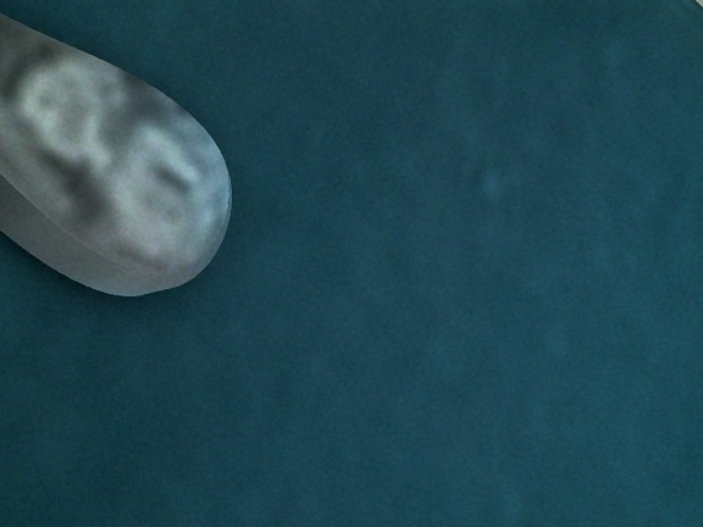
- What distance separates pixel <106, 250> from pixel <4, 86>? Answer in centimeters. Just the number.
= 3
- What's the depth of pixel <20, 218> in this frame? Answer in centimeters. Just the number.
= 59
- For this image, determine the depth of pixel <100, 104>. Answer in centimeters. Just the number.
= 60
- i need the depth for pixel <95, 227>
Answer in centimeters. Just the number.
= 60
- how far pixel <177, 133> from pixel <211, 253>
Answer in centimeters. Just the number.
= 2
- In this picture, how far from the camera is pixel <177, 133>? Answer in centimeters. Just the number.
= 62
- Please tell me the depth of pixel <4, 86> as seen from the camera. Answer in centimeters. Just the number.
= 59
